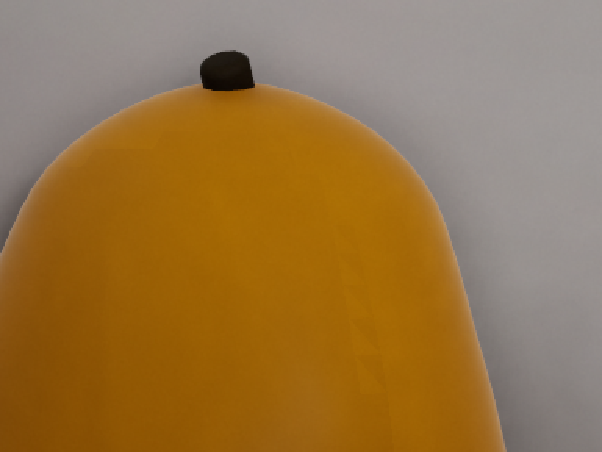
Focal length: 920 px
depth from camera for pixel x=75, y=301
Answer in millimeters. Close to 72 mm.
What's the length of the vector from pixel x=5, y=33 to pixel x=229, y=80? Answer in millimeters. Roughly 47 mm.
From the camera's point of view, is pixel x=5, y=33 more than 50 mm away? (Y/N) Y
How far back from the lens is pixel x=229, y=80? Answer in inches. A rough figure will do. That's 3 in.
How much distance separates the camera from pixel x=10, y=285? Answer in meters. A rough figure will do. Maybe 0.08 m.
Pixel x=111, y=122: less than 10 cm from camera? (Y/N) Y
